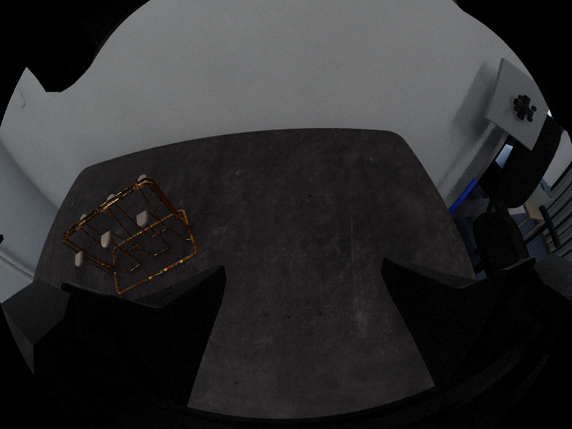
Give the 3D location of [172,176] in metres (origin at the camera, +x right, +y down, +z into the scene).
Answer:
(-0.329, -0.111, 0.528)

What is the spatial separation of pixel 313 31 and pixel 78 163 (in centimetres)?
112.1

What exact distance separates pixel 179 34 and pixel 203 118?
11.23 inches

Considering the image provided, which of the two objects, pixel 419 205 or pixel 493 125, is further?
pixel 493 125

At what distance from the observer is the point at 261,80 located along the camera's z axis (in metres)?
0.484

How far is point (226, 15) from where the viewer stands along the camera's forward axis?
12.46 inches

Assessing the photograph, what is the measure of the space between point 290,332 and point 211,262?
0.199m

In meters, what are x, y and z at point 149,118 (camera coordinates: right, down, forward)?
(-0.460, -0.322, 0.535)

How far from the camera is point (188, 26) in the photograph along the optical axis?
0.322m

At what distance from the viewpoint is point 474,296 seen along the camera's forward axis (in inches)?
1.65

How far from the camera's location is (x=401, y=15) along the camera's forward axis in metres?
0.291

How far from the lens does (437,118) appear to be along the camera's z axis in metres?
0.555

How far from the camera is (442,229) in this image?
1.301 feet

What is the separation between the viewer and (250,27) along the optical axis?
35.3cm

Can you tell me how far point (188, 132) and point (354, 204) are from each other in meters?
0.574

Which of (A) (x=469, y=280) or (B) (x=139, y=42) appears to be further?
(B) (x=139, y=42)

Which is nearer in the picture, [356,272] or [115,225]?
[356,272]
